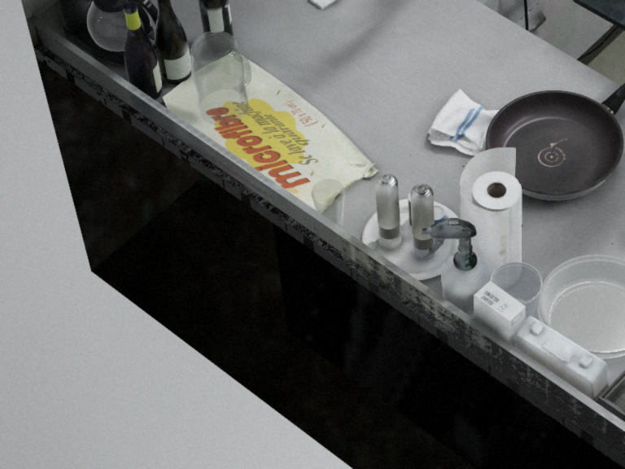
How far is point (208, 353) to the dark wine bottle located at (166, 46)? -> Roughly 3.5 feet
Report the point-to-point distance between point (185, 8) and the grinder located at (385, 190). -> Roughly 3.1 feet
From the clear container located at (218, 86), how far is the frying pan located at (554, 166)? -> Roughly 2.6 feet
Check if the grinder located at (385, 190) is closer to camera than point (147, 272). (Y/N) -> Y
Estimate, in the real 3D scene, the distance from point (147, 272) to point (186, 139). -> Roughly 3.4 feet
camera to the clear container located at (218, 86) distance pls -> Roughly 15.5 feet
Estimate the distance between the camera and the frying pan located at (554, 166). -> Roughly 15.4 feet
